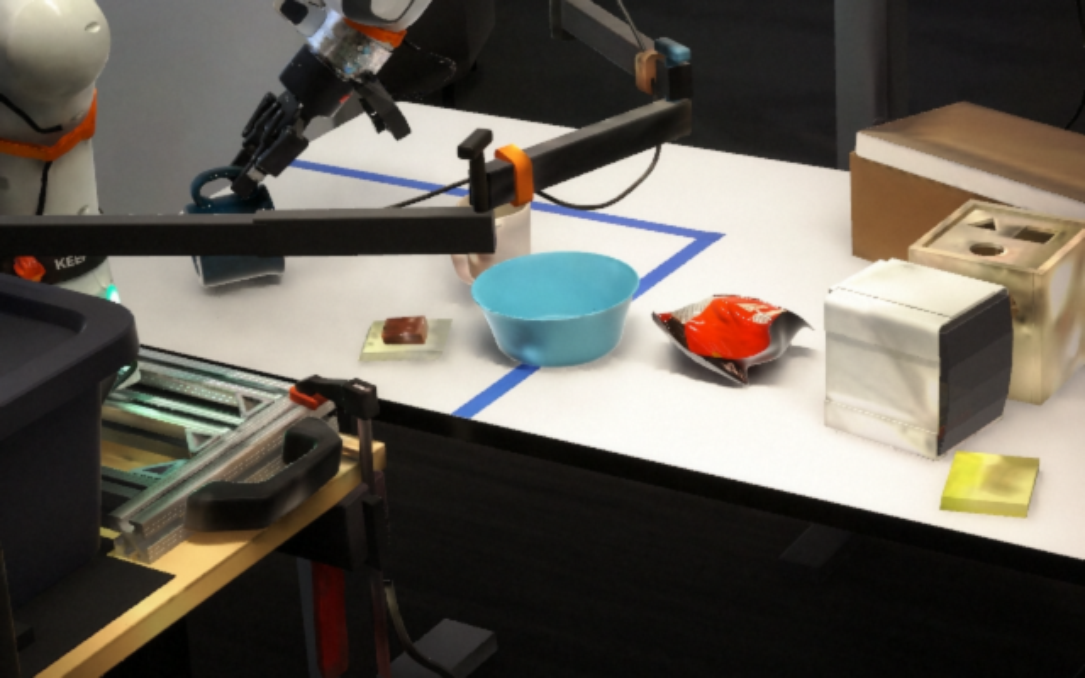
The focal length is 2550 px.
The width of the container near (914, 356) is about 0.18 m.
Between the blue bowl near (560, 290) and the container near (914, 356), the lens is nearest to the container.
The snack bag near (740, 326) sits 2.50 m from the camera.
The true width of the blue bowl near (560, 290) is 0.15 m.
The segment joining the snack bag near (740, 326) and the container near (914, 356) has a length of 0.23 m.
